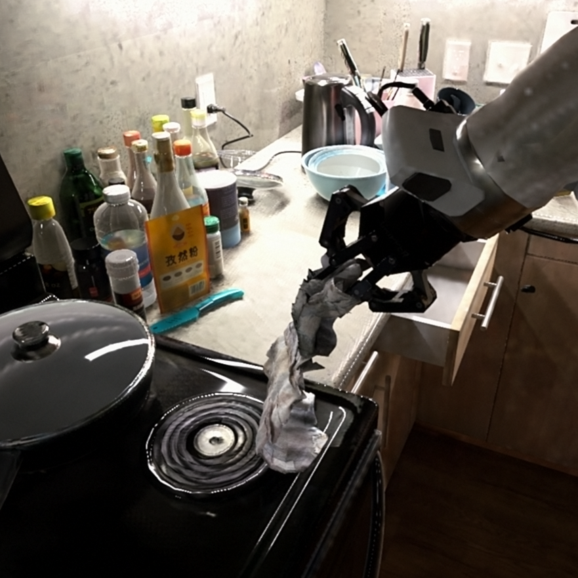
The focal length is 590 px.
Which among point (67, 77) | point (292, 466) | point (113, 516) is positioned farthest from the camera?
point (67, 77)

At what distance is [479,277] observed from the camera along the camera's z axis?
1171mm

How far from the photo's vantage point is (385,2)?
1837mm

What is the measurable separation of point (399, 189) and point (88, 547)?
1.516ft

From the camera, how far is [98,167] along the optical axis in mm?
1168

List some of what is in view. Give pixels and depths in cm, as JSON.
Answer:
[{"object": "tall glass bottle", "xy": [169, 192], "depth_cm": 99.8}, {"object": "glass lid", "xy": [108, 353], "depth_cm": 71.3}, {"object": "yellow pouch", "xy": [187, 227], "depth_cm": 100.9}, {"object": "gray cloth", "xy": [317, 309], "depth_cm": 55.8}]

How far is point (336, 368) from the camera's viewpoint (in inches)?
35.20

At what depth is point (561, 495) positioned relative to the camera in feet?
5.609

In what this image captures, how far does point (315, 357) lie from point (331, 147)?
72.7 centimetres

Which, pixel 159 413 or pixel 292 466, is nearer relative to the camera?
pixel 292 466

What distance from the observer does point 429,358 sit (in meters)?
1.109

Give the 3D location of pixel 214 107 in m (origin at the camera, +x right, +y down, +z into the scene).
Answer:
(-0.180, -0.440, 1.433)

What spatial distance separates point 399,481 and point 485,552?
1.013ft

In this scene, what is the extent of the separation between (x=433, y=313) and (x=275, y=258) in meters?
0.352

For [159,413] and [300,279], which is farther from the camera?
[300,279]

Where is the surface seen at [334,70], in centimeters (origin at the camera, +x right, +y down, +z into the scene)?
(15.6, -75.3, 202.0)

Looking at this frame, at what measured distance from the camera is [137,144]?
1041 mm

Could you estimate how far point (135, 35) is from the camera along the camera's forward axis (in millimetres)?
1178
